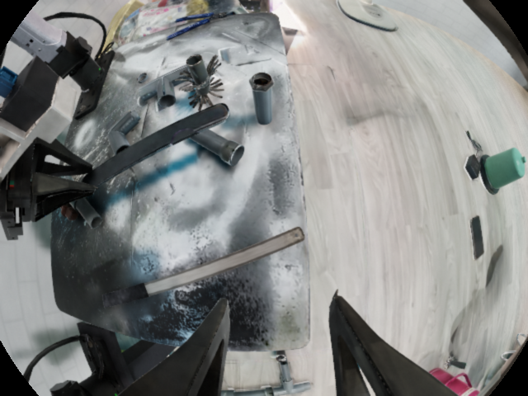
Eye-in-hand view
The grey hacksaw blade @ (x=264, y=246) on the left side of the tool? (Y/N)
Y
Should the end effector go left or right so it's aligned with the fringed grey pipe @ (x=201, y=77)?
left
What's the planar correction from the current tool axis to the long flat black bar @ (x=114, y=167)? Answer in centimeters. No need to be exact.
left 16 centimetres; up 4 centimetres
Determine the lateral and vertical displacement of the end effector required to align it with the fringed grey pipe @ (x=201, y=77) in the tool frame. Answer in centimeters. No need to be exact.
left 10 centimetres; up 13 centimetres
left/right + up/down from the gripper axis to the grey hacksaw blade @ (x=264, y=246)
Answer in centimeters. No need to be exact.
left 1 centimetre; down 6 centimetres
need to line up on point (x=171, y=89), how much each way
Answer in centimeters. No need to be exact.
left 16 centimetres; up 12 centimetres
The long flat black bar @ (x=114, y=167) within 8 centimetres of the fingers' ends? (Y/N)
N
